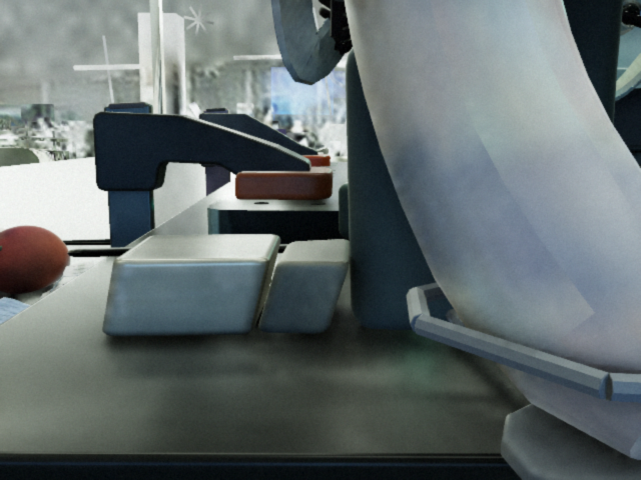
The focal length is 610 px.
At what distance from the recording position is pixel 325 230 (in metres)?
0.23

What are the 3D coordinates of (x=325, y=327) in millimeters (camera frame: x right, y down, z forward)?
(1, 19, 130)

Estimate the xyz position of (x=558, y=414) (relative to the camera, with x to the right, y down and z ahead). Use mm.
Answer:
(29, 21, 73)

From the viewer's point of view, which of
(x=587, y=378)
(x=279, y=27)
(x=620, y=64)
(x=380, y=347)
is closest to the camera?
(x=587, y=378)

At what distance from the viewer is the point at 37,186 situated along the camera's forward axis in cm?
171.6

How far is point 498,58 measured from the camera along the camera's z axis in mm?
80

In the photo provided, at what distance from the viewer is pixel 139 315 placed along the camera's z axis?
0.13 metres

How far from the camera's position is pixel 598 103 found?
0.08 metres

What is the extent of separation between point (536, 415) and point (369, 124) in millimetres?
66

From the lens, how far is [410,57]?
85mm

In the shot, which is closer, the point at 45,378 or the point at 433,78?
the point at 433,78

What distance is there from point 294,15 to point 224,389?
5.93 inches

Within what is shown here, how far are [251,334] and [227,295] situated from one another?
0.01 m

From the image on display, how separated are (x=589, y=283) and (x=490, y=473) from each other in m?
0.03

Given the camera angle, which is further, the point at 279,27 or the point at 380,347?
the point at 279,27

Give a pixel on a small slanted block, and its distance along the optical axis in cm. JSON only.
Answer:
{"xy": [315, 263], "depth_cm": 12.6}

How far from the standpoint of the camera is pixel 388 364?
0.12 metres

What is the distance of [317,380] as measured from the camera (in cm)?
10.8
